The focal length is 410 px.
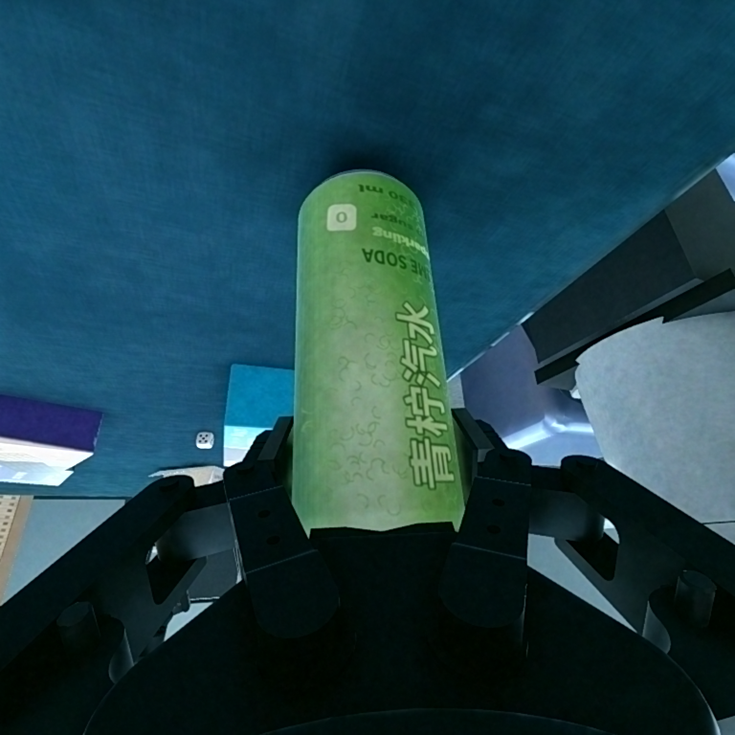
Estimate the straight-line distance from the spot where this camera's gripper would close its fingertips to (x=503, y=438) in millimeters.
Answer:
469

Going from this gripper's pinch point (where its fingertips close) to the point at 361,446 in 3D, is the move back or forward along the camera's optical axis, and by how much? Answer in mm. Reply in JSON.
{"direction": "back", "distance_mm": 38}

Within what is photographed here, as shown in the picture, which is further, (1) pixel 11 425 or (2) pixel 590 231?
(1) pixel 11 425

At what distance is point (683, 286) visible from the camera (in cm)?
28.1

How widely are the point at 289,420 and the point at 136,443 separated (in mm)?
535

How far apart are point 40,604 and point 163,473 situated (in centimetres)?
73.4

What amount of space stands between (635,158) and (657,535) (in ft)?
0.584

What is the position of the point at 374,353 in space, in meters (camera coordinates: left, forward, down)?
(-0.002, 0.128, -0.004)

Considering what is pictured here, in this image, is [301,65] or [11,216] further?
[11,216]

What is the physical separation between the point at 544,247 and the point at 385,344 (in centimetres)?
15.7

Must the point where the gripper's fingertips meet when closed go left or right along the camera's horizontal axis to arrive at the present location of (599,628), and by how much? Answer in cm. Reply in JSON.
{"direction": "right", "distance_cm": 3.3}

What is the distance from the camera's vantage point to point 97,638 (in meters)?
0.070

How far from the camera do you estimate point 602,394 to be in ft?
1.105

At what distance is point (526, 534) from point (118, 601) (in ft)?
0.261

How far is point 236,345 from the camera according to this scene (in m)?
0.330

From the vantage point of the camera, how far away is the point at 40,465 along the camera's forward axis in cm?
47.6

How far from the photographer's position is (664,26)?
0.139m

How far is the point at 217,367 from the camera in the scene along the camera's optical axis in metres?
0.365

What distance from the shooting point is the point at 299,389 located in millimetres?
139

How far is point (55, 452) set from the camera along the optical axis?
42.5 cm

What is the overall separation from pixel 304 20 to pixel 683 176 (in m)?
0.184

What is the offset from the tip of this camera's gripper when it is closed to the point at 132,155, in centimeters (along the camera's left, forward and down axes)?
(10.3, 2.0, -11.8)

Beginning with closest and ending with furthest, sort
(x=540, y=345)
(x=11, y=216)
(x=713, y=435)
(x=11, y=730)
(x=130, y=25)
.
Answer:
1. (x=11, y=730)
2. (x=130, y=25)
3. (x=11, y=216)
4. (x=713, y=435)
5. (x=540, y=345)

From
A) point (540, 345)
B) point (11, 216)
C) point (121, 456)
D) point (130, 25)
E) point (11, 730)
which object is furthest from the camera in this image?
point (121, 456)

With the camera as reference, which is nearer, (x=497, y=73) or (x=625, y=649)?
(x=625, y=649)

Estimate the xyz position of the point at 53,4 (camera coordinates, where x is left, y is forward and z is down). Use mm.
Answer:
(98, 127, -113)

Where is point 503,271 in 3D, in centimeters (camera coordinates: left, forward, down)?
(-8.5, 25.6, -6.0)
